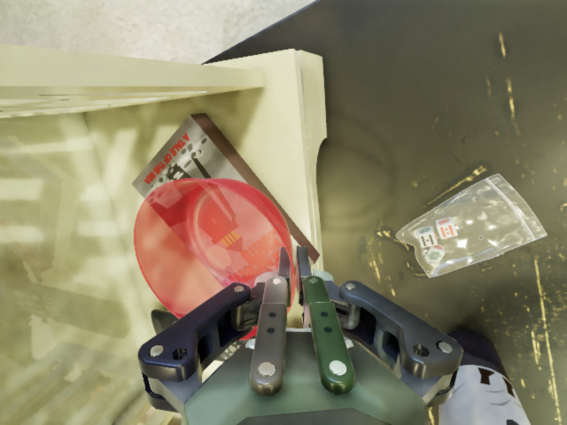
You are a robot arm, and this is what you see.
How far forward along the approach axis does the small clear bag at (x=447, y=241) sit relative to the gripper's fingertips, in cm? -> The small clear bag at (x=447, y=241) is 10.0 centimeters ahead.
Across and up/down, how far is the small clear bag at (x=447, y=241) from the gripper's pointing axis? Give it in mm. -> Aligning the claw with the small clear bag at (x=447, y=241) in the gripper's own frame takes 163 millimeters right and 39 millimeters down.
